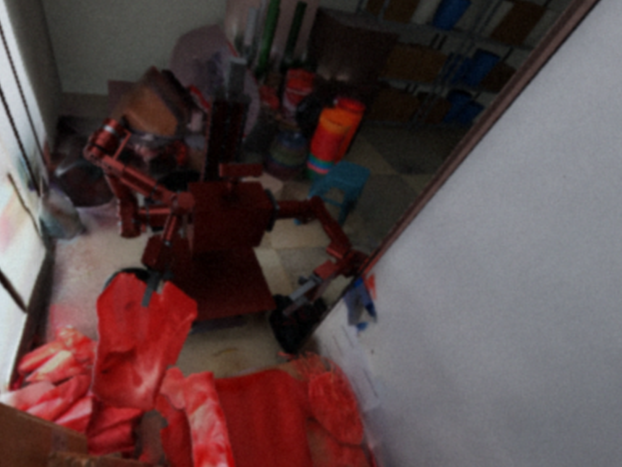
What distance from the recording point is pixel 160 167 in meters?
2.34

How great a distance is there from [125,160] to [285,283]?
1383mm

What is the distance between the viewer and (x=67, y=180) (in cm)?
174.1

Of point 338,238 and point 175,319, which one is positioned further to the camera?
point 338,238

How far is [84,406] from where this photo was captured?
929 millimetres

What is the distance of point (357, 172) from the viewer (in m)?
2.37

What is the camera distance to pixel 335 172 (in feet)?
7.42

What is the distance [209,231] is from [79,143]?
5.616 feet

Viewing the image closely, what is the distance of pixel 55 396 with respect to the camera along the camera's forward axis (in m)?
0.90

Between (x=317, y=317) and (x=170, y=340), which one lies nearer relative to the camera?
(x=170, y=340)

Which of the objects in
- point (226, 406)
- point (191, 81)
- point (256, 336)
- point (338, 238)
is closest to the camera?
point (226, 406)

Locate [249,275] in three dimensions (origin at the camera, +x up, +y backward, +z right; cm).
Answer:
(-22.4, -158.2, -34.0)

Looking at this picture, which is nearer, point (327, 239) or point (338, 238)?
point (338, 238)

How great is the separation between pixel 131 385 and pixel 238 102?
0.96 m

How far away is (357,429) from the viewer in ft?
3.36

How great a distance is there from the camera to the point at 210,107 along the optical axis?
41.39 inches

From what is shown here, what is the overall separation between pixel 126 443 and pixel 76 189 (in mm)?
1610

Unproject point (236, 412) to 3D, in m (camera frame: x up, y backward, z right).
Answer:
(-0.557, -0.874, -0.232)

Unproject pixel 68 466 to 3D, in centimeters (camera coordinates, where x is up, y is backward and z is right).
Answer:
(-57.5, -58.0, -59.0)

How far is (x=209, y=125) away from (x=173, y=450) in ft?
3.52

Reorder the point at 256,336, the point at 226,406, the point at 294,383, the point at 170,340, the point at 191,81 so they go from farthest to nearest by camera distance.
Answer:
the point at 191,81
the point at 256,336
the point at 294,383
the point at 226,406
the point at 170,340

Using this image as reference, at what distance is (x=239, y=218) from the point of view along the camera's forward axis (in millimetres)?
1140

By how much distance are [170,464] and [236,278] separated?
90.6cm
